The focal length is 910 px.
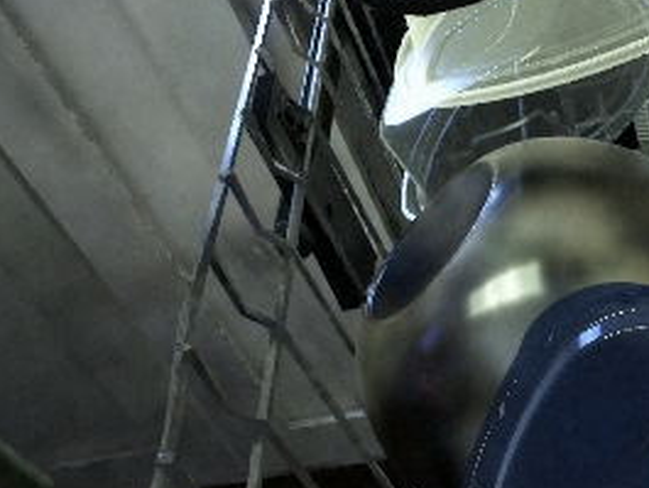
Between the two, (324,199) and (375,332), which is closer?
(375,332)

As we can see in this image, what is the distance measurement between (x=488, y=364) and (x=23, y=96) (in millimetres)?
477

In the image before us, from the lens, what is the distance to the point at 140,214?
0.74m

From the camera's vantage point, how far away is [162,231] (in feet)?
2.52

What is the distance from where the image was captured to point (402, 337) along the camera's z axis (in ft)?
1.11

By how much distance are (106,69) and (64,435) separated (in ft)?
1.55

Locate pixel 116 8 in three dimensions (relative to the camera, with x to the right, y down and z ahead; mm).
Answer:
(-139, -158, 624)

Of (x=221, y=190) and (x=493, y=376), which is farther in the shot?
(x=221, y=190)

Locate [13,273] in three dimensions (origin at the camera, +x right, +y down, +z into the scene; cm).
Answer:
(-26.3, 2.4, 80.8)

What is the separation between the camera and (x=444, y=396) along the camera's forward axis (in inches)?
12.67

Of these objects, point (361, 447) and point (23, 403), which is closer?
point (361, 447)

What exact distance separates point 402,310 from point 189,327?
0.09 m

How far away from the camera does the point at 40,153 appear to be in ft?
2.33

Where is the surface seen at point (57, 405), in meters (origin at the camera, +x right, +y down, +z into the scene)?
(-0.265, 0.161, 0.952)

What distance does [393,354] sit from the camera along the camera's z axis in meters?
0.34

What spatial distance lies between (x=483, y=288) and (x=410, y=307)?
3.4 cm

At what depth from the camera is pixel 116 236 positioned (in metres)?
0.77

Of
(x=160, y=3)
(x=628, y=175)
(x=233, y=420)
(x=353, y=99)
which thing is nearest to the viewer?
(x=628, y=175)

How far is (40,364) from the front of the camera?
35.70 inches

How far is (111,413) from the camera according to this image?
95.3 cm

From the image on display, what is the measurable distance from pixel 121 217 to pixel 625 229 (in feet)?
1.68

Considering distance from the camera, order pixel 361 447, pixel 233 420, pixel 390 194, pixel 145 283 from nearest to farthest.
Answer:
pixel 361 447
pixel 390 194
pixel 145 283
pixel 233 420

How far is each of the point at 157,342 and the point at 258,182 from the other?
223 mm
